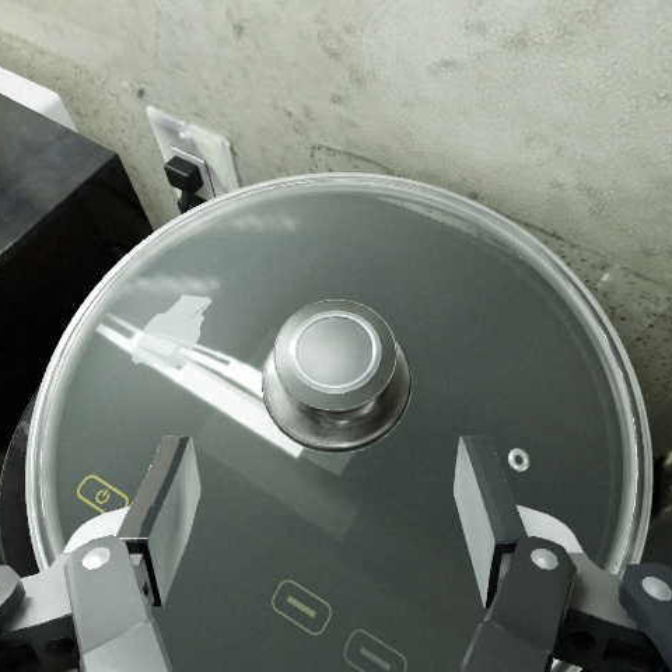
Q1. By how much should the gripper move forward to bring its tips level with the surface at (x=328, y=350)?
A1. 0.042 m

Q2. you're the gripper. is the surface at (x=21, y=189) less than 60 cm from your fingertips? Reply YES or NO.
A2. YES

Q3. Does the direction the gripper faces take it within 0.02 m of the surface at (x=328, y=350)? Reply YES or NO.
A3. YES

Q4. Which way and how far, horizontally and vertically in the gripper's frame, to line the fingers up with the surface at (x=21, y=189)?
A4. 0.198 m to the left; 0.035 m up

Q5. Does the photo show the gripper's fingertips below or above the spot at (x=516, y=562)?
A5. above

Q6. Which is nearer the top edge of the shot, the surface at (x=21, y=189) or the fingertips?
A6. the surface at (x=21, y=189)

